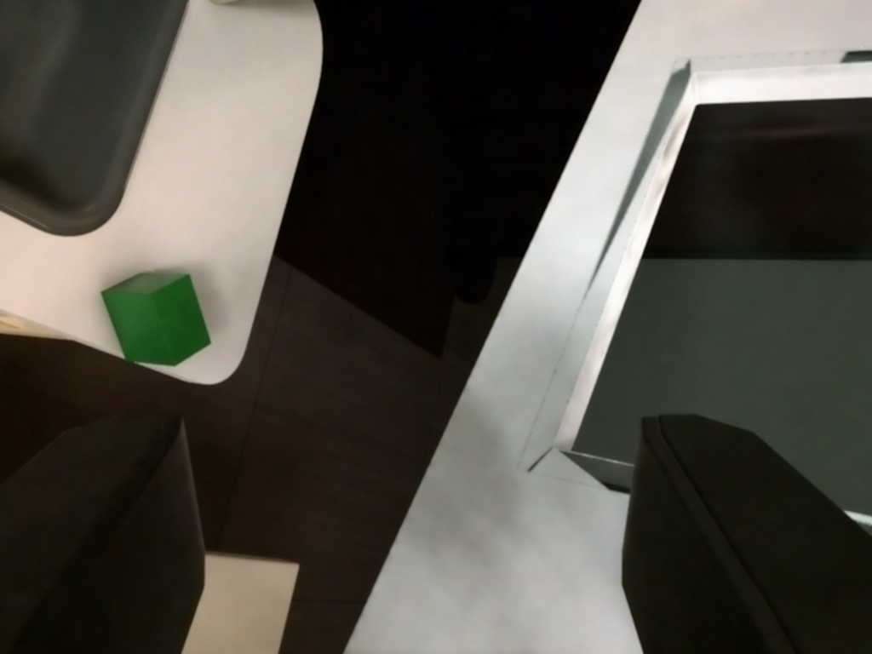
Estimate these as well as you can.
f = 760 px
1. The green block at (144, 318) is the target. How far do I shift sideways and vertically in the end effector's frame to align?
left by 5.4 in; down by 4.2 in
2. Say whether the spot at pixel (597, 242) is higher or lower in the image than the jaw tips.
higher
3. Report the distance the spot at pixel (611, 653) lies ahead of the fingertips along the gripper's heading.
0.3 in
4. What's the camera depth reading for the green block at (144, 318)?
14.5 in
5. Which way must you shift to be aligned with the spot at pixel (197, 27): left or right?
left
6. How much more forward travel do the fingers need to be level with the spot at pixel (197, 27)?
14.8 in
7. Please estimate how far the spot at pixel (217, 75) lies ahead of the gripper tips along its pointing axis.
14.9 in
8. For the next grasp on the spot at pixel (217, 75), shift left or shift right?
left
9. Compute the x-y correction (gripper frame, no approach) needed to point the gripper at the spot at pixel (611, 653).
right by 1.2 in; down by 1.6 in
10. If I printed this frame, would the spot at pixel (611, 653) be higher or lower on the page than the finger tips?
lower
